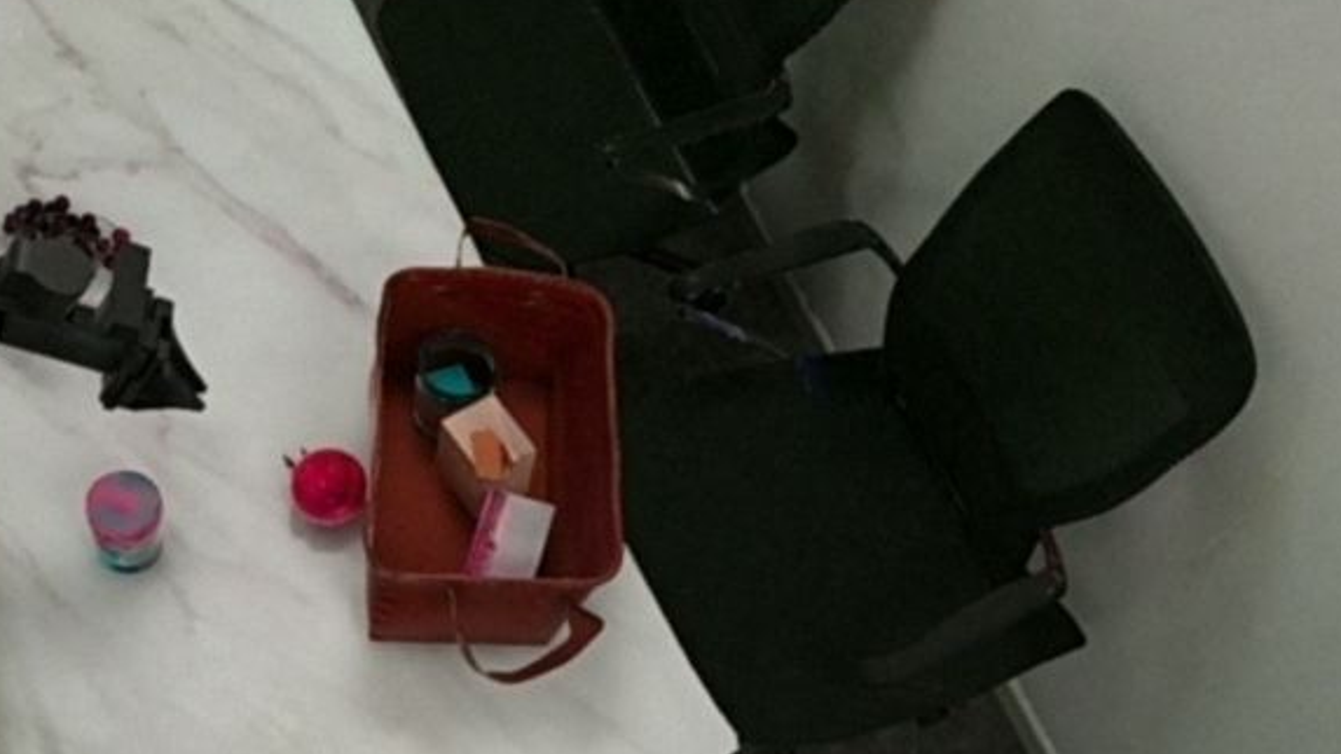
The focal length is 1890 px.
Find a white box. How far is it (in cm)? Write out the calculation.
Pixel: (499, 549)
Opposite edges: (477, 531), (542, 550)
Size in the image = sqrt((542 - 477)^2 + (550 - 531)^2) = 68 px
True size: about 6.9 cm
Distance = focal length * true size / size in the image = 1890 * 6.9 / 68 = 191.8 cm
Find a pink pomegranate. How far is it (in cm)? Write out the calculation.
Pixel: (314, 478)
Opposite edges: (290, 490), (367, 475)
Size in the image = sqrt((367 - 290)^2 + (490 - 475)^2) = 78 px
True size: about 8.0 cm
Distance = focal length * true size / size in the image = 1890 * 8.0 / 78 = 193.8 cm
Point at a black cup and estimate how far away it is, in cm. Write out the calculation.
Pixel: (434, 357)
Opposite edges: (412, 407), (489, 342)
Size in the image = sqrt((489 - 412)^2 + (407 - 342)^2) = 101 px
True size: about 11.3 cm
Distance = focal length * true size / size in the image = 1890 * 11.3 / 101 = 211.5 cm
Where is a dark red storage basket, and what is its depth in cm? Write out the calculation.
Pixel: (558, 345)
Opposite edges: (370, 450), (619, 450)
Size in the image = 619 - 370 = 249 px
True size: about 24.9 cm
Distance = focal length * true size / size in the image = 1890 * 24.9 / 249 = 189.0 cm
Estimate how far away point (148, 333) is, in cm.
171.7
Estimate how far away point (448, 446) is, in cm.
199.1
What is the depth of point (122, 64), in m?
2.238
